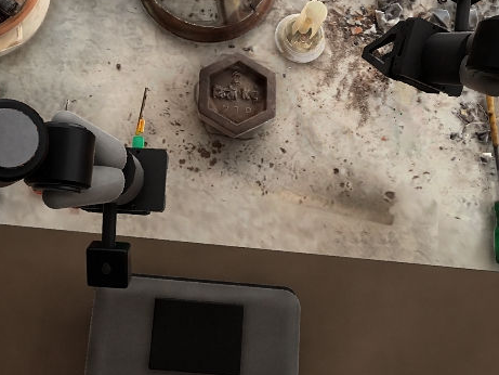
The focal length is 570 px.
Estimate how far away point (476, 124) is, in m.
0.80
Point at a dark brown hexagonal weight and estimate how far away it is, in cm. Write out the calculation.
Location: (227, 81)
Edge pixels: (237, 52), (237, 136)
Apparent size = 136 − 52 = 84 px
Physical size ≈ 11.5 cm
Distance = focal length × physical size ÷ apparent size = 570 × 11.5 ÷ 84 = 78.0 cm
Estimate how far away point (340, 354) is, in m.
1.44
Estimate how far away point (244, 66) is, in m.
0.76
